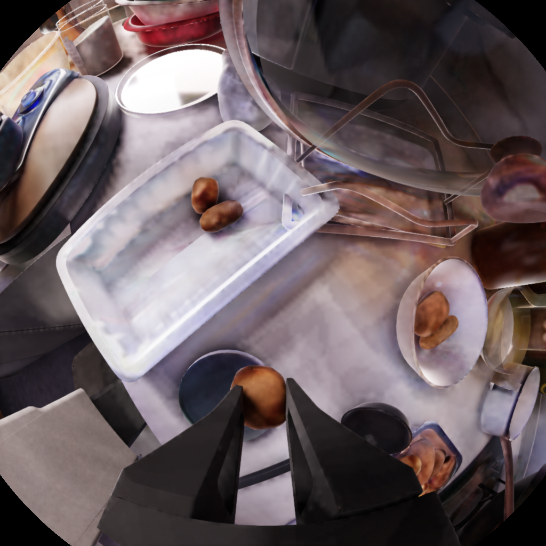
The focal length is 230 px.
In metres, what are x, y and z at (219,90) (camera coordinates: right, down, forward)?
(-0.060, -0.205, 0.203)

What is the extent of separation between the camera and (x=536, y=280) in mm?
159

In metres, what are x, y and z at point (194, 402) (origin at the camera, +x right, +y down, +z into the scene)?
(-0.068, 0.113, 0.174)

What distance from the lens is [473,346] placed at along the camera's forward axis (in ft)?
0.597

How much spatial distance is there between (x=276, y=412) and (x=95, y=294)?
17.8 cm

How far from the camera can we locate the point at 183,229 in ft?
0.664

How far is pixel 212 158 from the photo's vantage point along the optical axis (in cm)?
19.4

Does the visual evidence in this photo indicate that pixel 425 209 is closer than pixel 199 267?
No

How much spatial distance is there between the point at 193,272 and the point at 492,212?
0.228 m

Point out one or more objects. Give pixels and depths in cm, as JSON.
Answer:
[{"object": "round lid", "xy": [188, 77], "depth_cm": 22.4}]

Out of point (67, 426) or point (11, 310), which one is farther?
point (11, 310)

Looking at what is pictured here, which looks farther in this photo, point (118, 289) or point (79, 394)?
point (79, 394)

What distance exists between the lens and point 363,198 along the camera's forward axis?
23.2cm

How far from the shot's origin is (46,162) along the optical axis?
0.143m

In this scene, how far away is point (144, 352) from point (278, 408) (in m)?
0.127

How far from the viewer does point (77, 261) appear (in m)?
0.156

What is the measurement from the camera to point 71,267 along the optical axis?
14.9 cm

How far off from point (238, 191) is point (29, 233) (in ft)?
0.768
